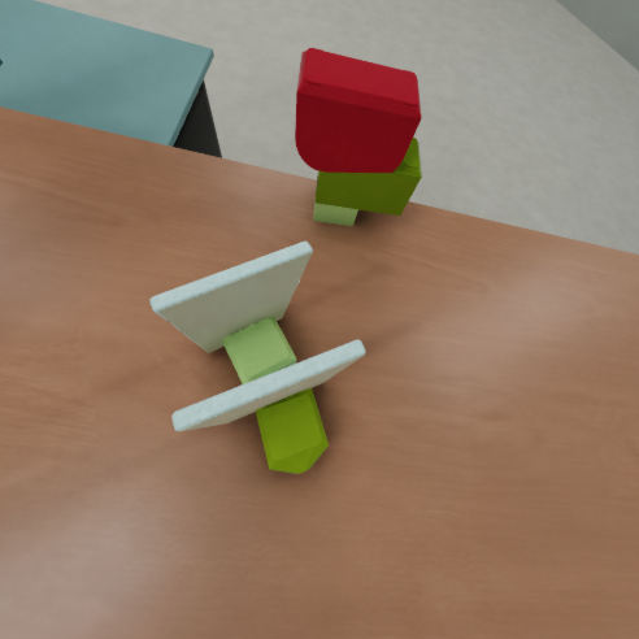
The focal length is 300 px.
**Question:** How far off is the white card seen at 281,433 from whoever took this picture? In centimeters, please. Number only.
**Answer:** 16.2

**Question:** Estimate the distance from the camera to the point at 253,208. In centimeters, please. Number only.
**Answer:** 23.1

**Question:** camera to the point at 588,608 distance pls
In centimeters, please. Number only.
**Answer:** 16.8

**Question:** Work out how far the point at 220,434 is from the camera's viewpoint. In centimeters, please. Number only.
**Answer:** 18.2

**Question:** Estimate depth: the point at 603,485. In centimeters, please. Number only.
**Answer:** 19.0

**Question:** Estimate the distance from the camera to the point at 611,476. In centimeters, please. Number only.
**Answer:** 19.2

**Question:** Please determine how far apart the point at 78,147 and the white card seen at 281,433 are. In centimeters, please. Number only.
**Answer:** 24.9

**Question:** Is the point at 68,638 nearer the camera than the point at 78,147 is?
**Answer:** Yep.

